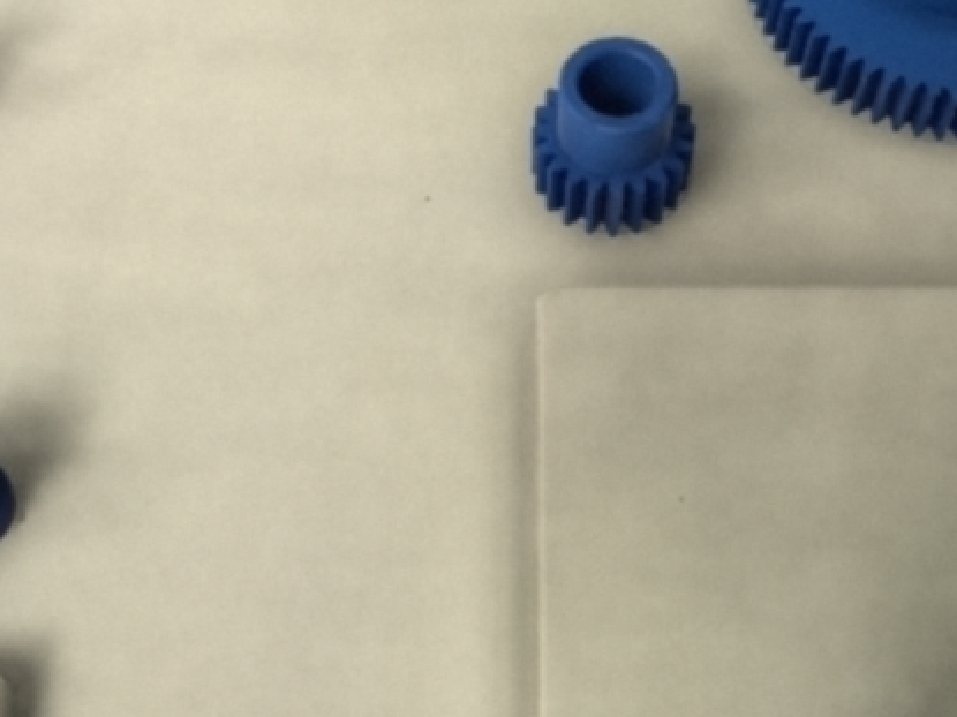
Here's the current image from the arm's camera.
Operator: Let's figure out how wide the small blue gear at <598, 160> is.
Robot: 22 mm
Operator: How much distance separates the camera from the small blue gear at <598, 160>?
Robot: 208 mm
